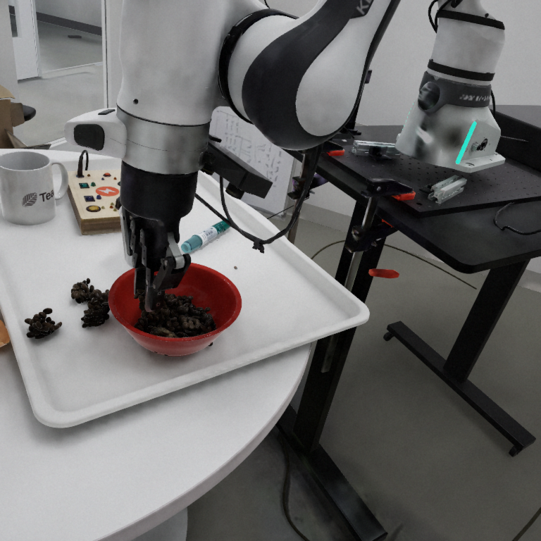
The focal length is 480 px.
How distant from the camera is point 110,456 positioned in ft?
1.550

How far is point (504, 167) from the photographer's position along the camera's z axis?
1087 millimetres

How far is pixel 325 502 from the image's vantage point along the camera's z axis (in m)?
1.262

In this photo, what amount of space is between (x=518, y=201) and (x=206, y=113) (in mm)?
718

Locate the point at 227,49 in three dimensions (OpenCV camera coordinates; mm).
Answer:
(-38, -192, 419)

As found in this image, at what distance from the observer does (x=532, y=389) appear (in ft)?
5.791

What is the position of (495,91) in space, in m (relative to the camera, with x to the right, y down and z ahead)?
(0.953, -0.756, 2.036)

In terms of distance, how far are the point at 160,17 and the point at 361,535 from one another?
3.794 ft

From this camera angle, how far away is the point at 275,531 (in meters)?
1.178

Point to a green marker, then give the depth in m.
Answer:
(202, 237), 0.807 m

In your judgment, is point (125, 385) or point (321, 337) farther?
point (321, 337)

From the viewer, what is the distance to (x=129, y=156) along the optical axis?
440 mm

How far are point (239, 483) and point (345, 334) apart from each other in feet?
1.722

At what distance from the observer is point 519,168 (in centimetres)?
113.5

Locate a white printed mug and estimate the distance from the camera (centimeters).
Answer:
[22,205], 76.7 centimeters

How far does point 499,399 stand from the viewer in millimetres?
1693

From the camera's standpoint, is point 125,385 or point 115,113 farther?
point 125,385

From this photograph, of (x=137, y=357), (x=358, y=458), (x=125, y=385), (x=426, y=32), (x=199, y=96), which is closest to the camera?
(x=199, y=96)

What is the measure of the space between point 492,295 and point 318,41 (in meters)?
1.298
